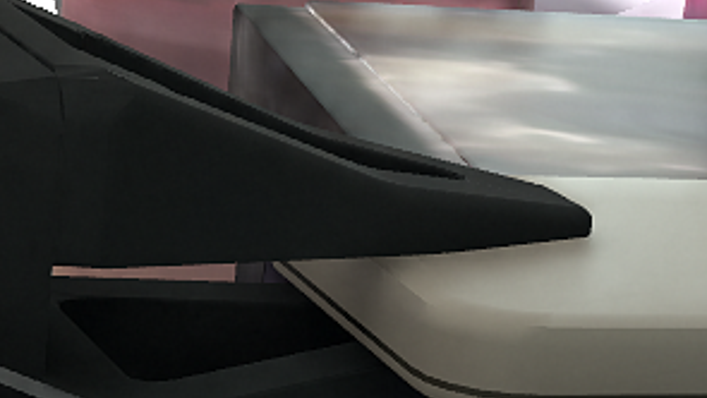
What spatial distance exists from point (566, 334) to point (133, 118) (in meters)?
0.052

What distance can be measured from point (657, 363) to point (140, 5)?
24.92 inches

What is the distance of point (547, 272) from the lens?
353 mm

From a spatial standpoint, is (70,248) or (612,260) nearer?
(70,248)

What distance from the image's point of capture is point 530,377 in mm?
331

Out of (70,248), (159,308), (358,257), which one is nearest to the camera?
(70,248)

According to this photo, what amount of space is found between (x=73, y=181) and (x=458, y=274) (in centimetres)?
5.0

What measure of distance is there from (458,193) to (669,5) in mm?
881

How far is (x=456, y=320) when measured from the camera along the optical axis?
33.3cm

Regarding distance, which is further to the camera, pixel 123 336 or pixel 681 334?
pixel 123 336

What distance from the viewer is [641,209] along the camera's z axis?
391 mm

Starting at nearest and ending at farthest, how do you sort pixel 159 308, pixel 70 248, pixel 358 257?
pixel 70 248 → pixel 358 257 → pixel 159 308

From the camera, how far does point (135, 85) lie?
323mm

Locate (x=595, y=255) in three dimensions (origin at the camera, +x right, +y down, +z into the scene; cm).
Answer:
(2.8, 0.7, 36.3)

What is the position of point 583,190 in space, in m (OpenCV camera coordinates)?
(0.029, -0.001, 0.400)

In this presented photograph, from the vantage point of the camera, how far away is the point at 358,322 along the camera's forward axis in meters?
0.356

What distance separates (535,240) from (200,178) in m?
0.053

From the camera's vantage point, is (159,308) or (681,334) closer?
(681,334)

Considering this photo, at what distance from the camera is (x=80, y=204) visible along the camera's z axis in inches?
12.65

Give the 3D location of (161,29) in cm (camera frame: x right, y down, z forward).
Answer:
(-5.9, -5.2, 95.7)

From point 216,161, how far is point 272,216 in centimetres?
1.1

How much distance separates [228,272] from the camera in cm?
96.6

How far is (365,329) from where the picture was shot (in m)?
0.354
